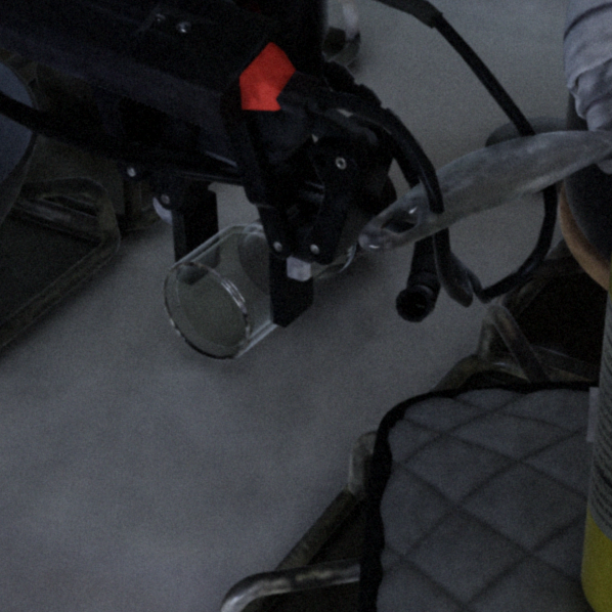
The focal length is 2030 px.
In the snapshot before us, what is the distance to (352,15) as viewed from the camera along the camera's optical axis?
105.8cm

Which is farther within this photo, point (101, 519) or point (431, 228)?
point (101, 519)

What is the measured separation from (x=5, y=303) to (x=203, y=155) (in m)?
0.14

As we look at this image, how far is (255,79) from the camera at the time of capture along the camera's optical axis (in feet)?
2.16

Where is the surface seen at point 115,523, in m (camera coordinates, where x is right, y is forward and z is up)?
(-0.072, 0.763, -0.082)

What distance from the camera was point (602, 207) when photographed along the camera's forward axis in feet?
2.60

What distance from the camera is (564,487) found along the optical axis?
0.70 meters

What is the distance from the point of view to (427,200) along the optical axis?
0.64 metres

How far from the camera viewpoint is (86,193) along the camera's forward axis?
89.3cm

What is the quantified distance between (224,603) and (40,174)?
0.37 metres

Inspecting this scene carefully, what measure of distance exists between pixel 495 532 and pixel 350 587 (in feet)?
0.27

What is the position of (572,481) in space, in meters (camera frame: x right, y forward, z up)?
(0.093, 0.706, -0.061)

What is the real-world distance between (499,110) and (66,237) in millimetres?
239

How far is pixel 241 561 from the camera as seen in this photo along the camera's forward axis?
0.75m

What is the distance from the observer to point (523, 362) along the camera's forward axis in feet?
2.57

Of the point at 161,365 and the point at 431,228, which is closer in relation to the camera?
the point at 431,228

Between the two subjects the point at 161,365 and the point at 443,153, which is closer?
the point at 161,365

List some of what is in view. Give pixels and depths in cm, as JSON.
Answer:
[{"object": "grate", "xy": [250, 604], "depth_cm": 71.4}, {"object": "clear grinder", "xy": [234, 270], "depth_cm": 82.1}]
